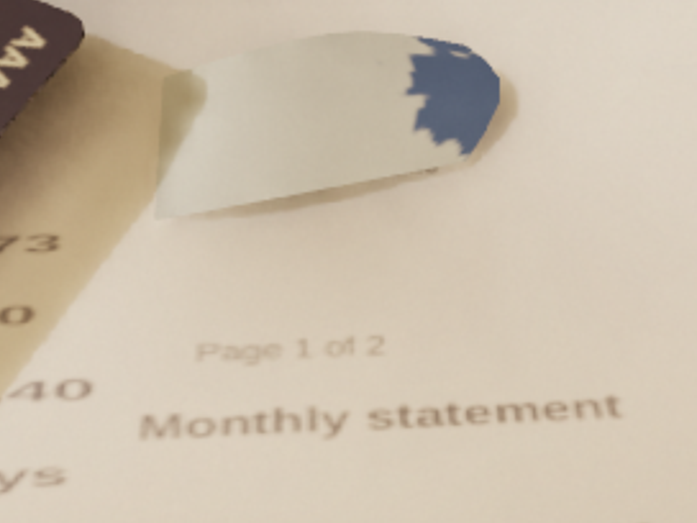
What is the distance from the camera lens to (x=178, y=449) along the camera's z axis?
12.0 cm

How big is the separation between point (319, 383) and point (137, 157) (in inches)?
1.60

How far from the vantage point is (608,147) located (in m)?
0.143

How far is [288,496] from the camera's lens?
0.117 m

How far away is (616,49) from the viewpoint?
15.2 cm

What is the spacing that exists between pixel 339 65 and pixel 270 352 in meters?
0.044

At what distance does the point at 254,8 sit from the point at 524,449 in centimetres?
7.6

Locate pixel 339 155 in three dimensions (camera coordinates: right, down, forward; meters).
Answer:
(-0.001, -0.014, 0.139)

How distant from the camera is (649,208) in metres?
0.137

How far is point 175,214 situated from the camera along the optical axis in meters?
0.136

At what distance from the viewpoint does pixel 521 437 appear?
12.1cm

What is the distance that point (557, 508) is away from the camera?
0.381ft

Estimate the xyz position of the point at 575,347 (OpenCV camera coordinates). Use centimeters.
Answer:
(2.7, 1.0, 12.7)

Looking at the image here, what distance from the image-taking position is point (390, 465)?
119mm

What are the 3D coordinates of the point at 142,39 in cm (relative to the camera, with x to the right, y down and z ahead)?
(-2.9, -3.1, 15.3)
